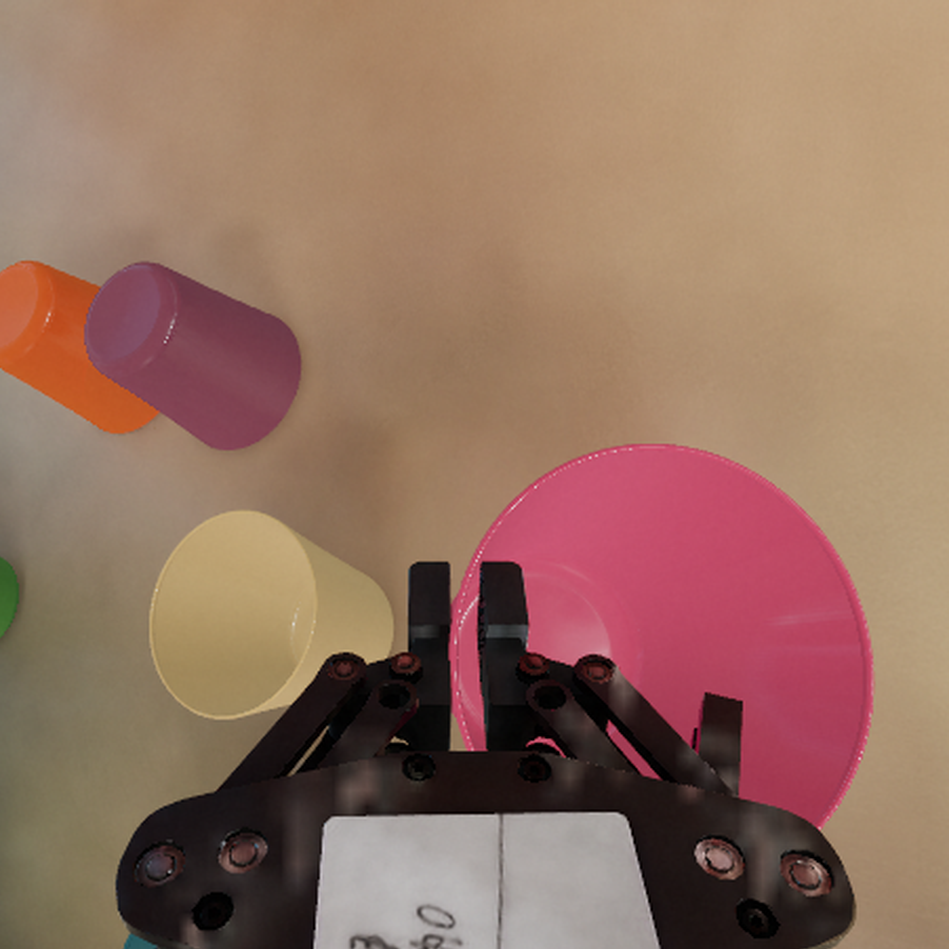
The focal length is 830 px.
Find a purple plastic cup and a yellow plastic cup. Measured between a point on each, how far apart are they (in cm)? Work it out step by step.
Purple plastic cup: at (247, 365), depth ~ 40.4 cm
Yellow plastic cup: at (270, 636), depth ~ 38.6 cm
Offset in the image plane ~ 13.0 cm
Depth offset = 40.4 - 38.6 = 1.8 cm
Straight-line distance = sqrt(offset in the image plane**2 + depth offset**2) = sqrt(13.0**2 + 1.8**2) = 13.1 cm
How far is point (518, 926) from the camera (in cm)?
9.7
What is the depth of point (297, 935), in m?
0.096
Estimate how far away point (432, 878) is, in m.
0.102
